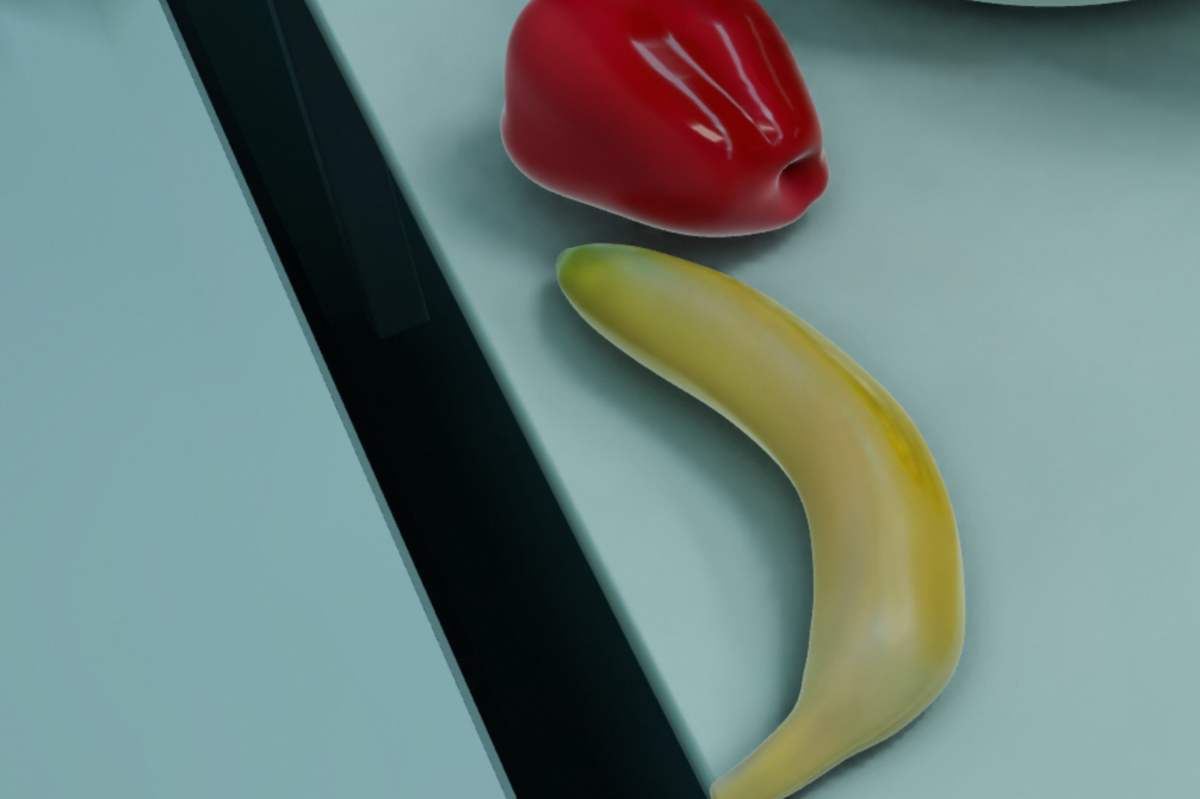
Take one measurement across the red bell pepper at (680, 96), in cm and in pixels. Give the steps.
True size ≈ 8.9 cm
Edges: (503, 83), (815, 107)
Size in the image = sqrt((815 - 503)^2 + (107 - 83)^2) = 313 px
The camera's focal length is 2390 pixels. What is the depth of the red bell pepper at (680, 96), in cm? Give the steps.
Distance = focal length * true size / size in the image = 2390 * 8.9 / 313 = 68.0 cm
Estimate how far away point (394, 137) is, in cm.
74.2
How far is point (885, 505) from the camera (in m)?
0.585
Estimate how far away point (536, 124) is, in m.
0.676
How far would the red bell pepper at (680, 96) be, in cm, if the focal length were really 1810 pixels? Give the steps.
Distance = focal length * true size / size in the image = 1810 * 8.9 / 313 = 51.5 cm
